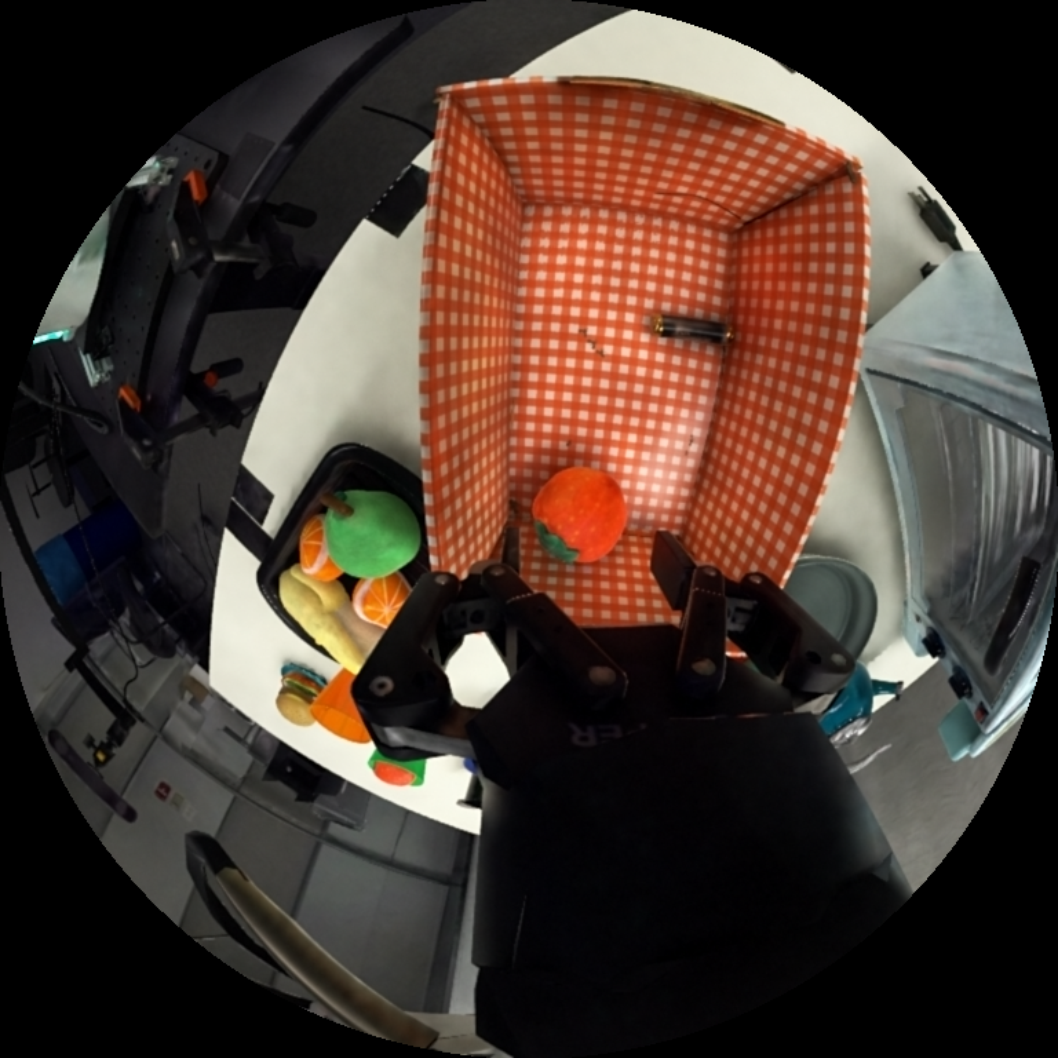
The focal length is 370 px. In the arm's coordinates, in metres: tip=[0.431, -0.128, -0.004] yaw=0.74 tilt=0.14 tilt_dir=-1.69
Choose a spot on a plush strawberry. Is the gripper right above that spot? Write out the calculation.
Plush strawberry: at (597, 510)
Where the gripper would land: (585, 519)
Offset right in the picture ≈ 0.006 m
Offset up in the picture ≈ 0.003 m
Picture right, in the arm's axes = (cos(yaw), sin(yaw)) = (cos(0.74), sin(0.74)) = (0.738, 0.674)
Picture up, in the arm's axes = (-sin(yaw), cos(yaw)) = (-0.674, 0.738)
Move = offset right × picture right + offset up × picture up = 0.006 × (0.738, 0.674) + 0.003 × (-0.674, 0.738) = (0.002, 0.006) m
New position = tip + move = (0.431, -0.128) + (0.002, 0.006) = (0.433, -0.122) m
Length of the move = √(0.002² + 0.006²) = 0.006 m
Lined up (within 0.02 m)? 0.006 < 0.02, so yes
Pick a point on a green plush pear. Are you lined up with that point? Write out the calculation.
Green plush pear: at (375, 521)
Where the gripper would land: (585, 519)
Offset right in the picture ≈ -0.117 m
Offset up in the picture ≈ -0.005 m
Picture right, in the arm's axes = (cos(yaw), sin(yaw)) = (cos(0.74), sin(0.74)) = (0.738, 0.674)
Picture up, in the arm's axes = (-sin(yaw), cos(yaw)) = (-0.674, 0.738)
Move = offset right × picture right + offset up × picture up = -0.117 × (0.738, 0.674) + (-0.005) × (-0.674, 0.738) = (-0.083, -0.083) m
New position = tip + move = (0.431, -0.128) + (-0.083, -0.083) = (0.348, -0.211) m
Length of the move = √((-0.083)² + (-0.083)²) = 0.117 m
Lined up (within 0.02 m)? 0.117 ≥ 0.02, so no
